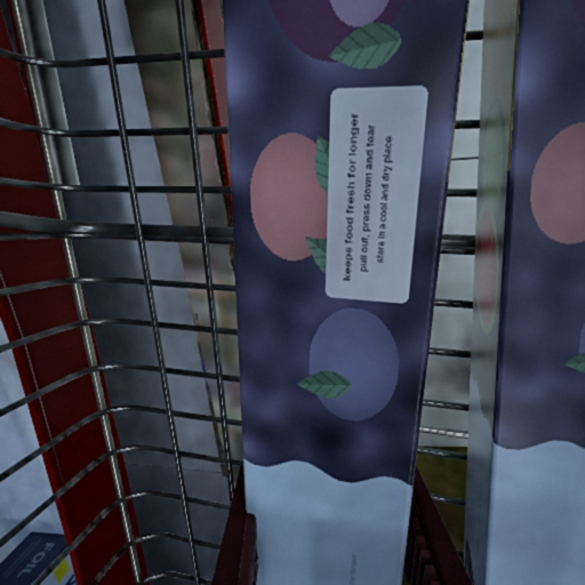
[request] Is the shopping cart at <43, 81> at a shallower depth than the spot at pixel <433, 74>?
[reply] no
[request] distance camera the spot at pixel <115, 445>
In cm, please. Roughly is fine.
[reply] Around 27 cm.
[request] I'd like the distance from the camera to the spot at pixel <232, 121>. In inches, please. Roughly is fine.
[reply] The spot at pixel <232, 121> sits about 3 in away.
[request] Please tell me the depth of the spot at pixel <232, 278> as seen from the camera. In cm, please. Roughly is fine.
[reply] Approximately 46 cm.
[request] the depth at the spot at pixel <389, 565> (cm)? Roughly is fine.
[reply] Estimated at 11 cm.
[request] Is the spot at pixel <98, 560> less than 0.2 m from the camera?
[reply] no
